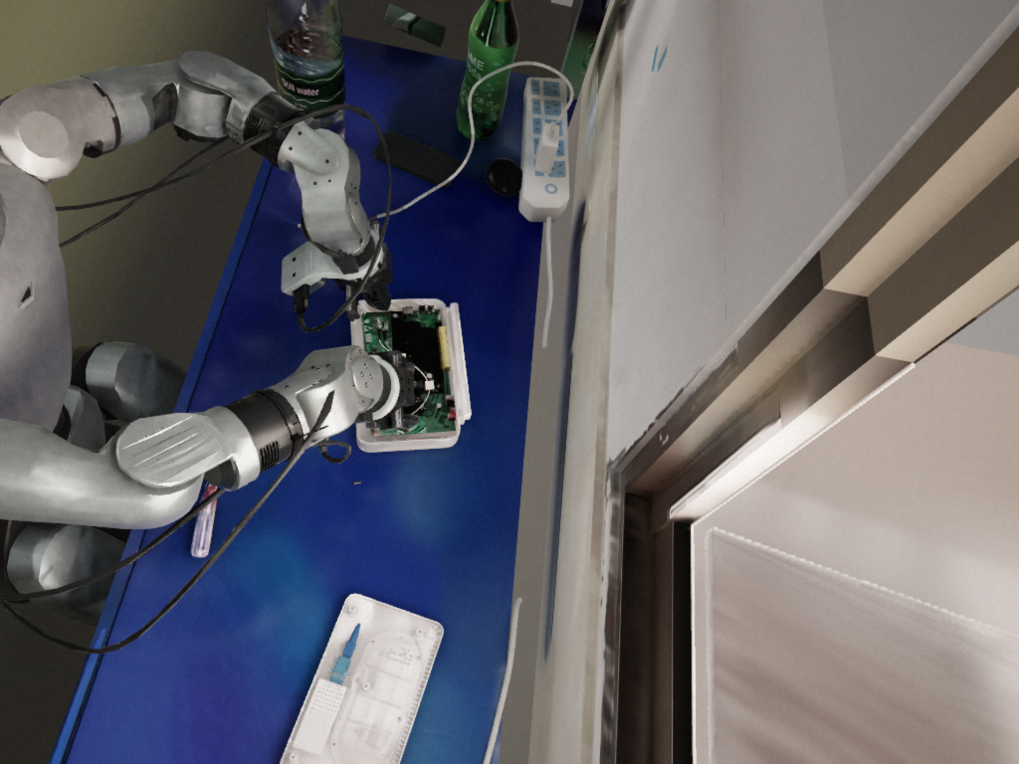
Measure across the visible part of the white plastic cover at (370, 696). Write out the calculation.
Real size ≈ 10.6 cm
Edge pixels: (314, 677), (416, 713)
Apparent size = √((416 - 314)² + (713 - 677)²) = 108 px
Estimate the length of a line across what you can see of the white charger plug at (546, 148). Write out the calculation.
Real size ≈ 7.3 cm
Edge pixels: (541, 172), (554, 121)
Apparent size = √((554 - 541)² + (172 - 121)²) = 53 px
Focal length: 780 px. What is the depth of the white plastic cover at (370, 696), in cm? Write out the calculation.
Depth = focal length · real size / apparent size = 780 · 10.6 / 108 = 76.6 cm
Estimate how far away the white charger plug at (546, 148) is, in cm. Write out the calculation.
Depth = focal length · real size / apparent size = 780 · 7.3 / 53 = 107.4 cm
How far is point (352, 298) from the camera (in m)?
0.76
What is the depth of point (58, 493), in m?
0.52
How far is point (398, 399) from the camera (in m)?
0.77
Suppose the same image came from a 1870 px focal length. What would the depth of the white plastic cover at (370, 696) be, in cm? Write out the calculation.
Depth = focal length · real size / apparent size = 1870 · 10.6 / 108 = 183.5 cm
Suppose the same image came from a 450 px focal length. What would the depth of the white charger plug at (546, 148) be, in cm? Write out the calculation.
Depth = focal length · real size / apparent size = 450 · 7.3 / 53 = 62.0 cm
